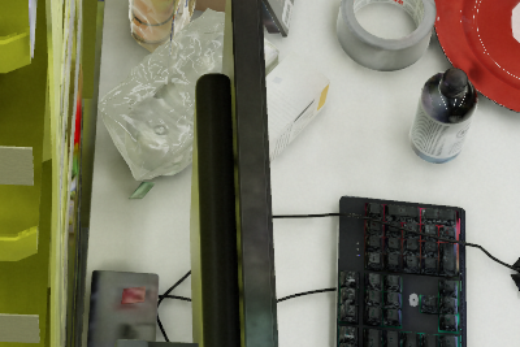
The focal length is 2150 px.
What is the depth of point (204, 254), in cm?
174.3
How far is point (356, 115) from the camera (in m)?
2.324
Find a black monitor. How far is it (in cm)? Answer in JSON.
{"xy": [246, 252], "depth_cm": 168.4}
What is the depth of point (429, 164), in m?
2.296
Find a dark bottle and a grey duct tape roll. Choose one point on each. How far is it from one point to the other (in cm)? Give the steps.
Dark bottle: pixel (445, 137), depth ~ 224.0 cm
Grey duct tape roll: pixel (368, 44), depth ~ 231.0 cm
Offset across the image ~ 12.2 cm
Depth offset = 231.0 - 224.0 = 7.0 cm
Straight-line distance = sqrt(offset across the image**2 + depth offset**2) = sqrt(12.2**2 + 7.0**2) = 14.1 cm
